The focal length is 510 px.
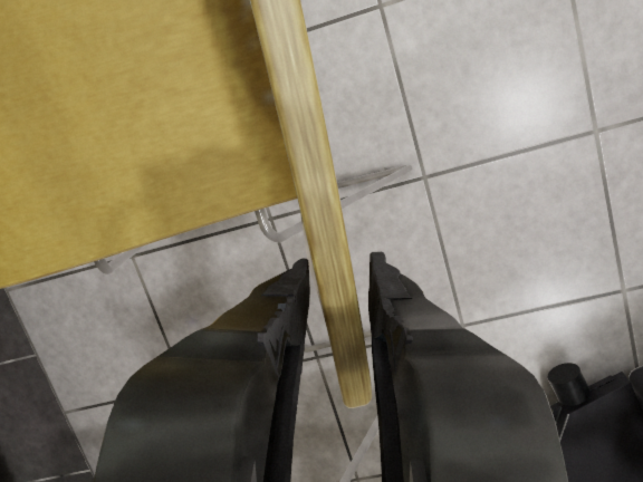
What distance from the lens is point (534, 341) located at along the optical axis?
0.97 m

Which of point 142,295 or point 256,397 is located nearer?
point 256,397

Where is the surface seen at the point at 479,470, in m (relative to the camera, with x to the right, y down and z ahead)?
(0.023, 0.033, 0.073)

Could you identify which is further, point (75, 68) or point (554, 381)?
point (554, 381)

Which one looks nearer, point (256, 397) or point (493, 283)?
point (256, 397)

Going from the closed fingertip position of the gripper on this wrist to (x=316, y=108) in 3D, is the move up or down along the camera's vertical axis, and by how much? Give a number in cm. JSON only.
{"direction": "up", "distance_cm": 3.7}

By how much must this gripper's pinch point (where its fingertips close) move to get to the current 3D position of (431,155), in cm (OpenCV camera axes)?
(19.1, -16.3, 75.3)

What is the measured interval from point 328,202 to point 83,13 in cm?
48.9

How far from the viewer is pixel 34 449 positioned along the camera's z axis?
1.23m

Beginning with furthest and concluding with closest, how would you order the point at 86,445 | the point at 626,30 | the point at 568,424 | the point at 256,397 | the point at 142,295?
the point at 86,445 > the point at 142,295 > the point at 568,424 > the point at 626,30 > the point at 256,397

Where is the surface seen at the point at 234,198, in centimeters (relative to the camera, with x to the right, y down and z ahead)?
(-8.7, -4.4, 53.1)

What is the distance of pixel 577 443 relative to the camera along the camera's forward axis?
923mm

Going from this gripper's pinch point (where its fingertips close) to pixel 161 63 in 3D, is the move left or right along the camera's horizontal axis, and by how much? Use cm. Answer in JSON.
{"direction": "left", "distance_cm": 15.8}

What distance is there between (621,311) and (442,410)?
1009mm

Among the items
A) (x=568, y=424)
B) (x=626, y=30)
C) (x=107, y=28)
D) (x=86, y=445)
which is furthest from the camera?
(x=86, y=445)

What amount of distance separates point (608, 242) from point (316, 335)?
57.7 centimetres

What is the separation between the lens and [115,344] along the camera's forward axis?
111.9 centimetres

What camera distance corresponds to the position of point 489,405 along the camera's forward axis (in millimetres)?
79

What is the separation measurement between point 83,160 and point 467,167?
0.62m

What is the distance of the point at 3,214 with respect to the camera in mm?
545

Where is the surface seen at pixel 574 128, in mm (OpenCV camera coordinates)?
(434, -193, 857)

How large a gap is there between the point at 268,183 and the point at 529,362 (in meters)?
0.71

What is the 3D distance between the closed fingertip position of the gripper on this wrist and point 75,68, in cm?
46.1

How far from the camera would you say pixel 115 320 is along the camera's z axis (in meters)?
1.10

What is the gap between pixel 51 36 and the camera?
19.75 inches

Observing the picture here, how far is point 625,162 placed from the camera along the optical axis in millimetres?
857

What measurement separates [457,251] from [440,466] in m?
0.90
